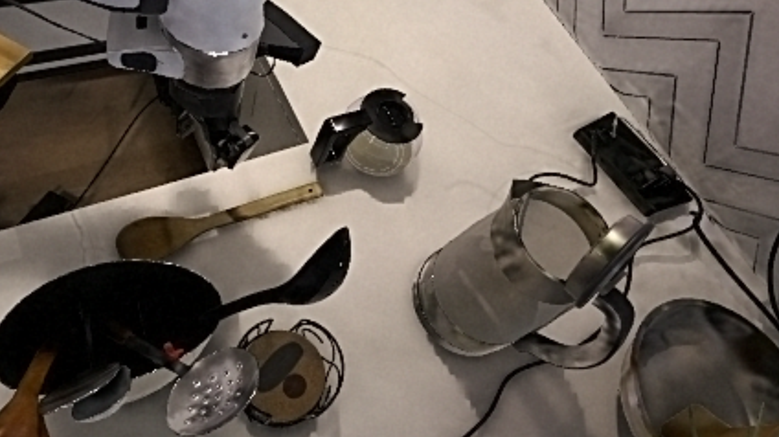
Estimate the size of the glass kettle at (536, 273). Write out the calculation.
Physical span ~ 22.0 cm
Endpoints: (437, 251), (624, 293)
Apparent span = sqrt((624 - 437)**2 + (293 - 251)**2) = 192 px
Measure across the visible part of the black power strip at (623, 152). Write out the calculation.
Physical span ~ 19.7 cm
Endpoints: (595, 120), (674, 209)
Apparent span = sqrt((674 - 595)**2 + (209 - 120)**2) = 119 px
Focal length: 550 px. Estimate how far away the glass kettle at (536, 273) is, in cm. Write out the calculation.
Distance = focal length * physical span / apparent span = 550 * 22.0 / 192 = 63.0 cm
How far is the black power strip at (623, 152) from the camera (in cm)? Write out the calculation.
Distance = focal length * physical span / apparent span = 550 * 19.7 / 119 = 91.1 cm
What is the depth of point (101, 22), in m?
2.005
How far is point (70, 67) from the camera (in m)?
1.887
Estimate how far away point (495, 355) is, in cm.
75.5
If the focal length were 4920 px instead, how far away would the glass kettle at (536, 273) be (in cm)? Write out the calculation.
Distance = focal length * physical span / apparent span = 4920 * 22.0 / 192 = 563.8 cm
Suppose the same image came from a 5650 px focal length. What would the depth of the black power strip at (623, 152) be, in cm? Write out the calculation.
Distance = focal length * physical span / apparent span = 5650 * 19.7 / 119 = 935.3 cm
